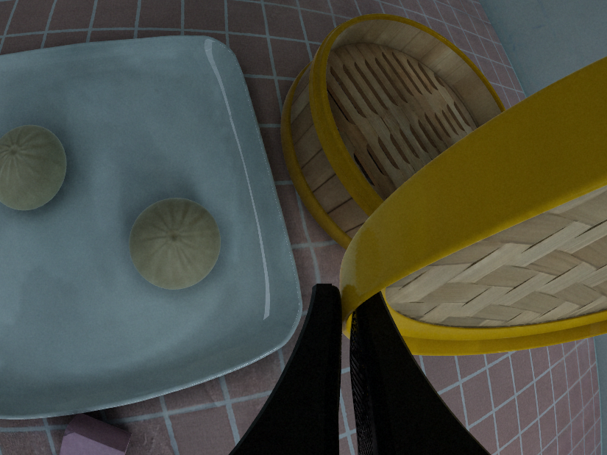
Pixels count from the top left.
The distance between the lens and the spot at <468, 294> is fourteen centimetres.
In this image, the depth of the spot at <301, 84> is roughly twenty-six centimetres.
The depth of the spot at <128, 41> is twenty-two centimetres.
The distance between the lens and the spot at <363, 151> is twenty-seven centimetres.
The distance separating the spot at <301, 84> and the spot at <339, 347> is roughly twenty-three centimetres.
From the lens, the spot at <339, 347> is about seven centimetres away.
